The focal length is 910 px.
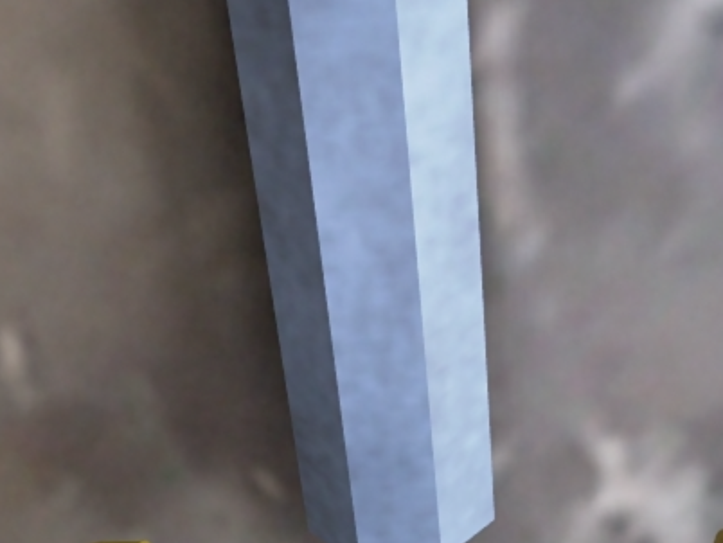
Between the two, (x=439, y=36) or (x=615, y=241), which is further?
(x=615, y=241)

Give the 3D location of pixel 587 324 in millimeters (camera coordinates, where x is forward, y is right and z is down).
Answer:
(151, 37, 9)

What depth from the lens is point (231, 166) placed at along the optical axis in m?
0.142

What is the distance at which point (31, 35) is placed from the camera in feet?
0.444

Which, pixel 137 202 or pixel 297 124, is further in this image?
pixel 137 202

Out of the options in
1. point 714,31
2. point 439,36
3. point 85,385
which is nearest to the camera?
point 439,36

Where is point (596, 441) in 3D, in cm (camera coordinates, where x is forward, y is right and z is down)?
(16.0, 4.1, 3.0)

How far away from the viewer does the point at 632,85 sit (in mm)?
135

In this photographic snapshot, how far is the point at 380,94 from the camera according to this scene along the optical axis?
107 mm

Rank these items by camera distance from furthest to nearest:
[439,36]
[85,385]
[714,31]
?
[85,385]
[714,31]
[439,36]

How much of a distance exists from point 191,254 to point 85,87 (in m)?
0.030

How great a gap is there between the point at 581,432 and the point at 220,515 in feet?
0.221

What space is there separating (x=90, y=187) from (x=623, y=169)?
3.27 inches

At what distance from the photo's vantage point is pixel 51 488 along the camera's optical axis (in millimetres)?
167

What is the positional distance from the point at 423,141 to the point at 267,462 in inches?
3.02

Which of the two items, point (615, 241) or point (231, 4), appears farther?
point (615, 241)

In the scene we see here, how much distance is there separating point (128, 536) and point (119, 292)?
50 mm

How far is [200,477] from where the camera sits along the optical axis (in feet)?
0.543

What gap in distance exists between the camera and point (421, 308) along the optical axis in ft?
0.386

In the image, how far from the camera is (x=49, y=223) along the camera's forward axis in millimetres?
147

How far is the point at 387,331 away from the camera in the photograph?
0.119m

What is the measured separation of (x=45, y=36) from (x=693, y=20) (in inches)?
3.71

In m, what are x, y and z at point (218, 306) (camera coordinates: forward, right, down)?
(0.152, -0.024, 0.006)
